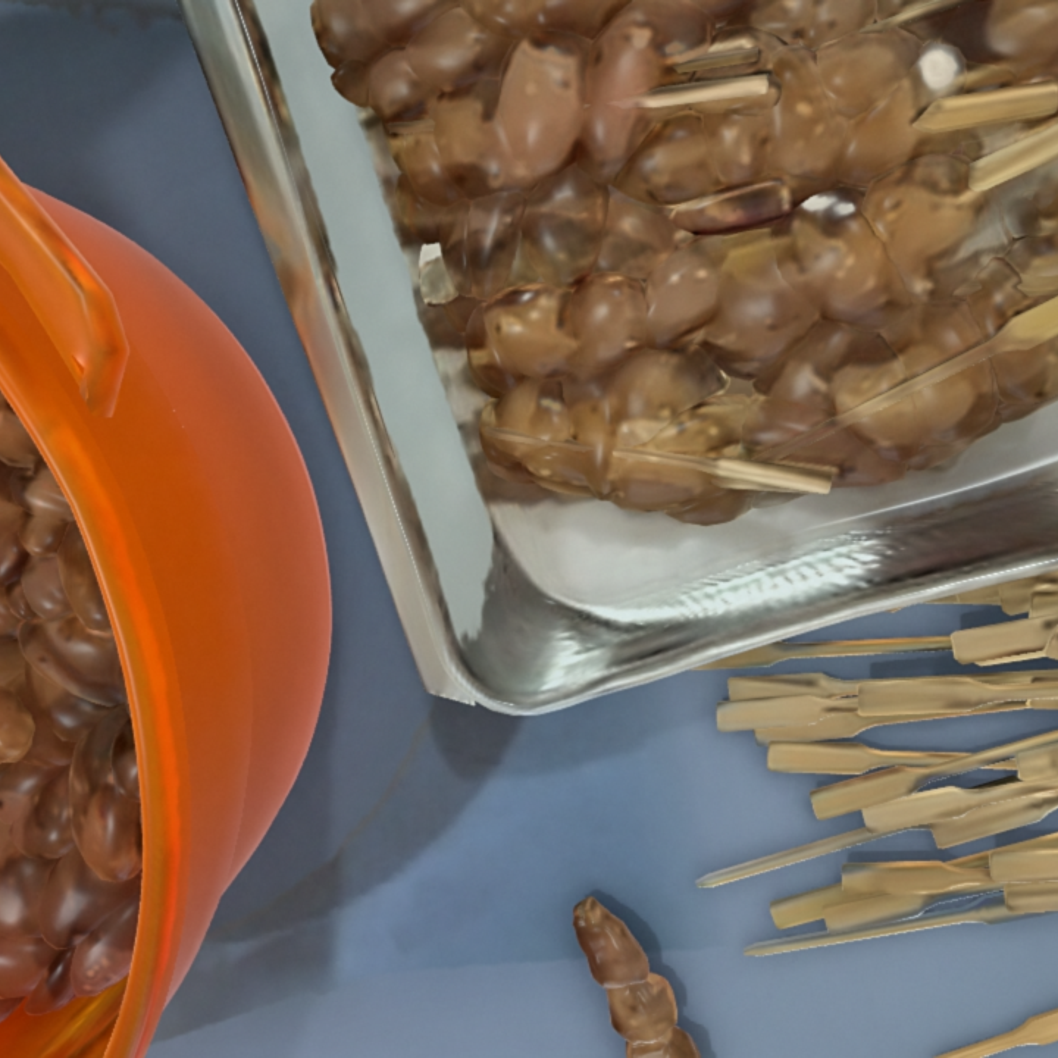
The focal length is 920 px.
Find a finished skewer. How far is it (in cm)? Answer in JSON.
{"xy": [913, 382], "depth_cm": 23.9}
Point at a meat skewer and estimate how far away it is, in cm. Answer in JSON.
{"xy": [639, 994], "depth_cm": 30.1}
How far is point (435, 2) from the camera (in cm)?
24.2
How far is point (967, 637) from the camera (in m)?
0.26
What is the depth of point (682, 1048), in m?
0.30
